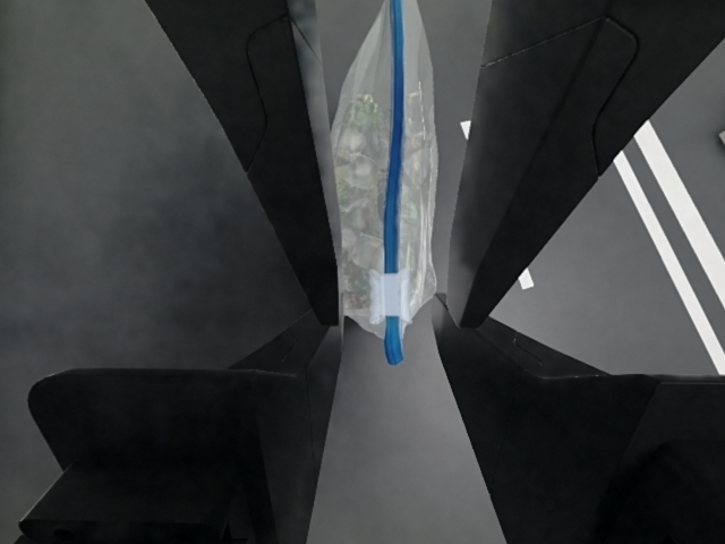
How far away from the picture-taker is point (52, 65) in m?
0.260

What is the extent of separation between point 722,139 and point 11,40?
641mm

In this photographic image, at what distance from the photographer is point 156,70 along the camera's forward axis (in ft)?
0.865

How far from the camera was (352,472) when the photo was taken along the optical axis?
7.95 inches

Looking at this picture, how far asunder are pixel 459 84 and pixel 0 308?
1.336 feet

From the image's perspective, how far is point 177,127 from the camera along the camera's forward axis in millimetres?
252

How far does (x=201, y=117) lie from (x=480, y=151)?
0.277 metres

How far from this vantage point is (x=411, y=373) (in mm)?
218

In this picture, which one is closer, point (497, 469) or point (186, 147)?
point (497, 469)

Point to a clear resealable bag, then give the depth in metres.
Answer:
(382, 121), 0.112 metres

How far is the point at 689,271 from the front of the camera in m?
0.245

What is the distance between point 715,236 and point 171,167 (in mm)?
439

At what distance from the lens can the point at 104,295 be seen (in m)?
0.218

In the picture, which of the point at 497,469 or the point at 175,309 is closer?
the point at 497,469

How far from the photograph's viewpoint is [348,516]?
19.6 centimetres

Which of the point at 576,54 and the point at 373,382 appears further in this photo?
the point at 373,382

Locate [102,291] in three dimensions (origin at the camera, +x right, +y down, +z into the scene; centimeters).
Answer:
(-19.5, 1.4, 21.8)

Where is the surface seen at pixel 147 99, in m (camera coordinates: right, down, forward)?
(-0.190, -0.152, 0.257)
